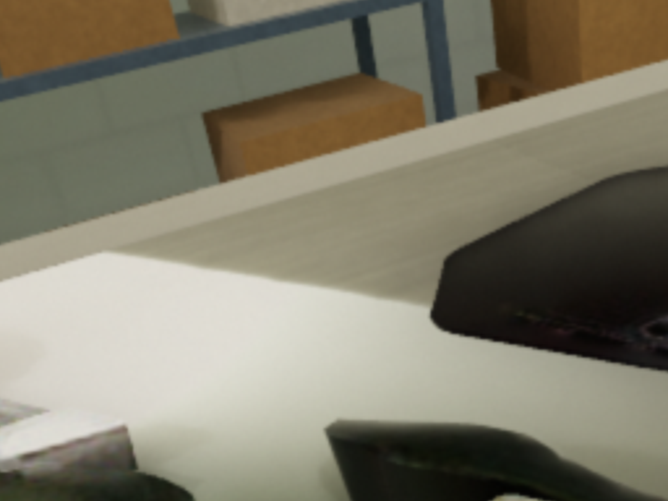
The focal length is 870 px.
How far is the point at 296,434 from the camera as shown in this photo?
0.814 ft

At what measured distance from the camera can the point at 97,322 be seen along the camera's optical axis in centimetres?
35.2

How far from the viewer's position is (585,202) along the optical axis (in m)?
0.363

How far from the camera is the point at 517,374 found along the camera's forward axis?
25.6cm

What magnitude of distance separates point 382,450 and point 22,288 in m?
0.272

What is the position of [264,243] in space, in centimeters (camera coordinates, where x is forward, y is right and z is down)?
(39.9, -3.0, -0.1)

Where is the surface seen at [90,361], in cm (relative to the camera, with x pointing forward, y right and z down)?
(32.0, -8.8, 4.2)

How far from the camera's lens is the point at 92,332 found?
0.343 m

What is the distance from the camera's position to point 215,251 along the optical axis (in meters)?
0.402

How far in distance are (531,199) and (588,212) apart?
1.72 inches

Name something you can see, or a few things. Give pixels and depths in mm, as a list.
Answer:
- black pouch (489, 486): 157 mm

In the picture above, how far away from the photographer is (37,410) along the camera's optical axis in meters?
0.269

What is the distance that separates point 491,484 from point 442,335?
0.132 meters

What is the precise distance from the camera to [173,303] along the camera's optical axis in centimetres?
35.5
